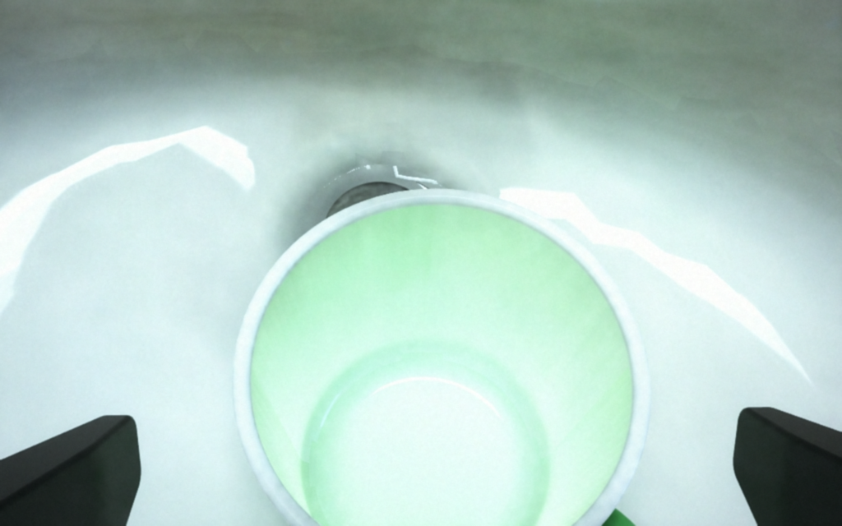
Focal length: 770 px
What lateral offset do the fingertips have to make up to be aligned with pixel [631, 374]?
1.4 inches to the right
Could you work out how far sideways the hand needs to shift to line up with pixel [648, 302]?
2.8 inches to the right
How far ahead of your fingertips is pixel [631, 374], counting only the way the gripper faces?
about 1.2 inches
Is pixel [441, 68] at a distance of less than 20 inches from the tips of the gripper fingers? Return a boolean.
true
remaining TCP advance to pixel [648, 302]?
about 4.8 inches
